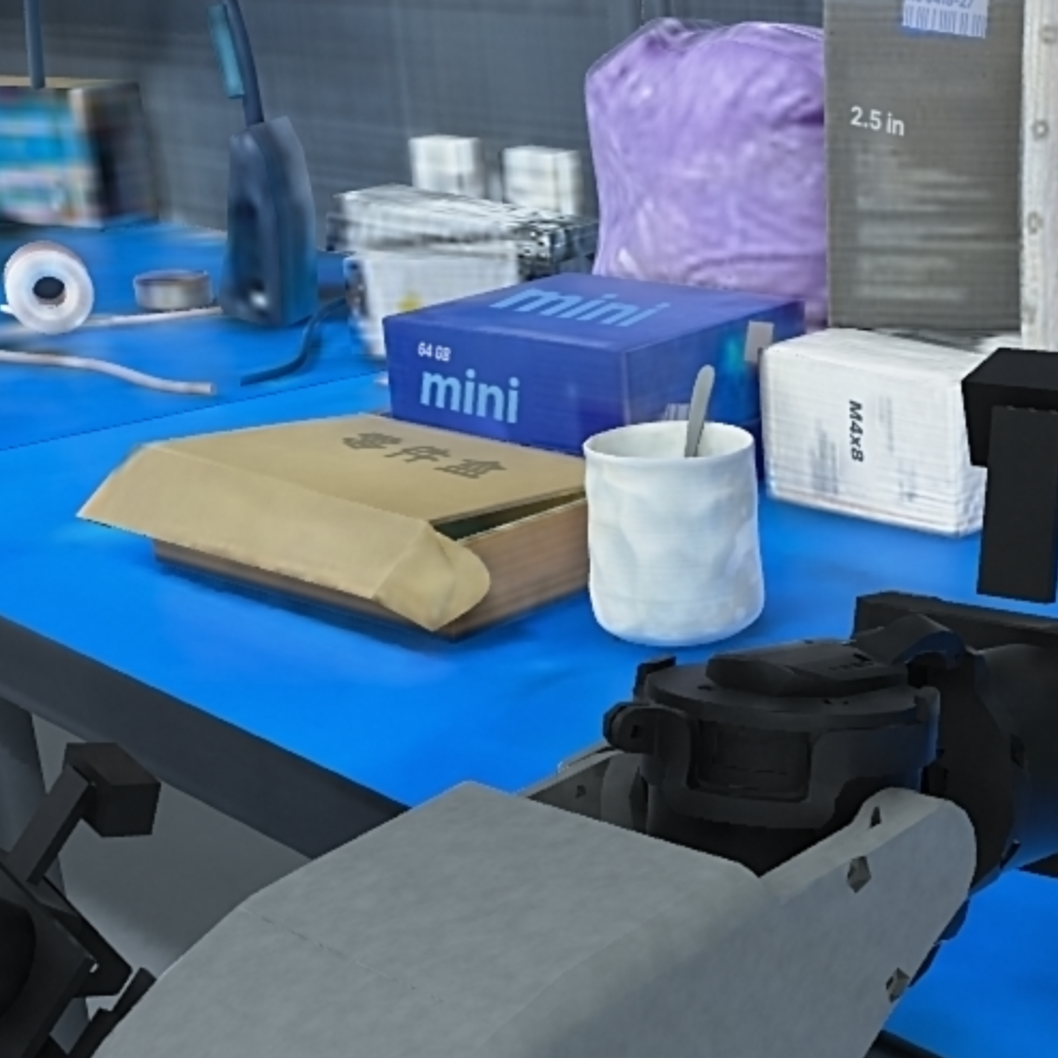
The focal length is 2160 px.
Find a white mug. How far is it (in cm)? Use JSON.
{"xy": [659, 569], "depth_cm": 101.1}
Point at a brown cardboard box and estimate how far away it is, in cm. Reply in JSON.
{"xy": [348, 505], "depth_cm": 105.1}
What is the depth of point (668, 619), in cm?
101.9
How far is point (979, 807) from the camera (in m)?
0.51
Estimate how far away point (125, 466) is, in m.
1.15
